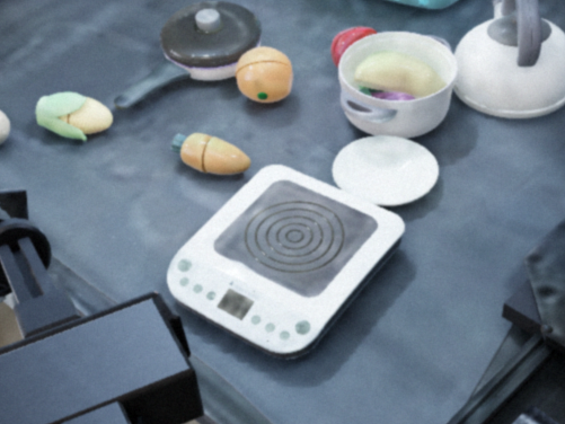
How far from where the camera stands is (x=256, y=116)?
1130mm

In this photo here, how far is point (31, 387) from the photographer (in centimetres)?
43.0

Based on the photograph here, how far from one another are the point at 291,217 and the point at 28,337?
0.53m

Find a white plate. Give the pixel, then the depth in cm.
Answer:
[371,174], 105.5 cm

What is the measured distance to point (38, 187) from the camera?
106.7 centimetres

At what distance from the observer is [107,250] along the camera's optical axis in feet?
3.28

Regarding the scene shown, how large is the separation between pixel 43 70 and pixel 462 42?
1.547 ft

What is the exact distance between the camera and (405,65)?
1080 millimetres

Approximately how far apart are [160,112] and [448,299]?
0.39 m

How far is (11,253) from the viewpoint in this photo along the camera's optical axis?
580 mm

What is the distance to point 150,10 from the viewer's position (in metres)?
1.28

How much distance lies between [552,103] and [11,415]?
2.638 feet

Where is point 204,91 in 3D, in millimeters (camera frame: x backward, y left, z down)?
(-1165, 86, -132)

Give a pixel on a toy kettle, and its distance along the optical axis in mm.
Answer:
(553, 80), 1086 mm

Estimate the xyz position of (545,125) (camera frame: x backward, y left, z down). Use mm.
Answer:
(-1098, -262, -87)

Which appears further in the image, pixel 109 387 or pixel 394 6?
pixel 394 6

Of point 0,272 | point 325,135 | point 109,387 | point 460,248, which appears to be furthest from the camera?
point 325,135

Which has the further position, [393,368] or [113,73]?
[113,73]

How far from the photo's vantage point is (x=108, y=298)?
3.146 feet

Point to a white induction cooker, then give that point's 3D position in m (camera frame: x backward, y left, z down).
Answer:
(298, 231), at (-0.962, -0.014, 0.018)

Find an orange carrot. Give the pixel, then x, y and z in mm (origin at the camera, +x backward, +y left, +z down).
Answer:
(234, 160), at (-1043, 48, -50)

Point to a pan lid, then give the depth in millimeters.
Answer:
[226,41], 1154 millimeters
